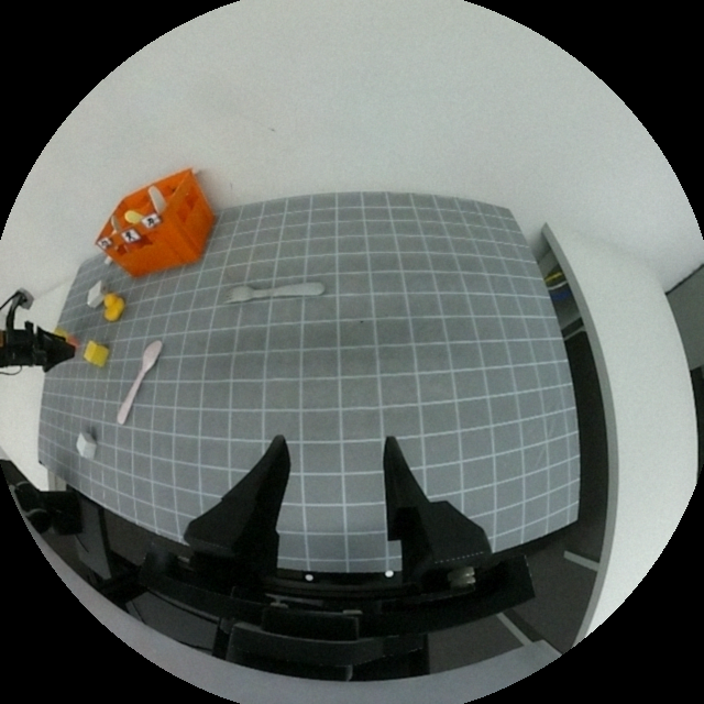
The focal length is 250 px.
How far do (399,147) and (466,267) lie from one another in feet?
0.813

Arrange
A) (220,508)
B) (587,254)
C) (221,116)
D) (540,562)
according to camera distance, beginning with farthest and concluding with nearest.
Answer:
(540,562) > (587,254) > (221,116) > (220,508)

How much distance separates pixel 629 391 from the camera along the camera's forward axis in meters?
0.312

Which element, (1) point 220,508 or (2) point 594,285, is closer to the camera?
(1) point 220,508

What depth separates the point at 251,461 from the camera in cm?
27.5

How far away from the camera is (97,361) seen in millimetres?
302

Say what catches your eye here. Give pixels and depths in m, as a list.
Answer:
- grey green fork (241, 292): 0.339 m
- orange cutlery holder (179, 215): 0.335 m
- pink spoon (149, 353): 0.311 m

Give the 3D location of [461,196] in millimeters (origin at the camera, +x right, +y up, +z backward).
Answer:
(235, 334, -441)

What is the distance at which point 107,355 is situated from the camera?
32.6cm

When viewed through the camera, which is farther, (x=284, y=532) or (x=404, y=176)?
(x=404, y=176)

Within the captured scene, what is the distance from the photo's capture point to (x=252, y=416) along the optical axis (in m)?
0.295

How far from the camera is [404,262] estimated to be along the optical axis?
0.367 metres

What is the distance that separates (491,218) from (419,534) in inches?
21.23

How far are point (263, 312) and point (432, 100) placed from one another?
0.436 metres

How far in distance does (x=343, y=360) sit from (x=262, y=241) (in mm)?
256

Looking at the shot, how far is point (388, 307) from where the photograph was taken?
1.117 ft

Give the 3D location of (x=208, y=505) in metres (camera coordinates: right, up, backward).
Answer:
(-0.188, -0.200, -0.253)

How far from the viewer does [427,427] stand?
0.287 metres
